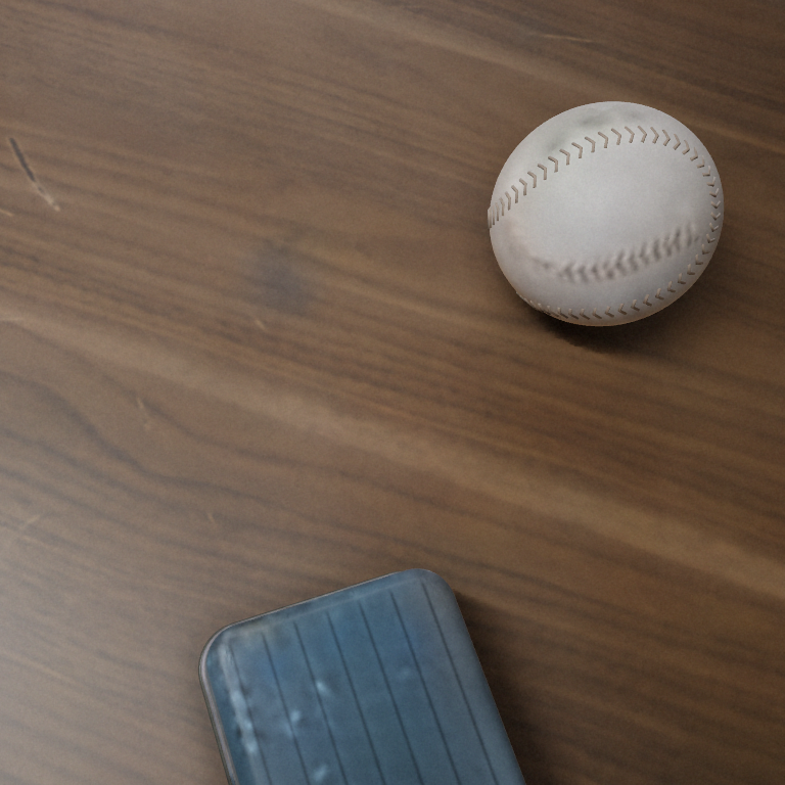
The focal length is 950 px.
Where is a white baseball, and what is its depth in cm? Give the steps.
Location: (639, 182)
Endpoints: (557, 115), (655, 312)
Size in the image = √((655 - 557)² + (312 - 115)²) = 220 px
Real size ≈ 7.1 cm
Depth = focal length × real size / size in the image = 950 × 7.1 / 220 = 30.7 cm
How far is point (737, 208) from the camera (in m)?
0.368
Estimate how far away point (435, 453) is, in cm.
33.1
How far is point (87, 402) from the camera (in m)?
0.335
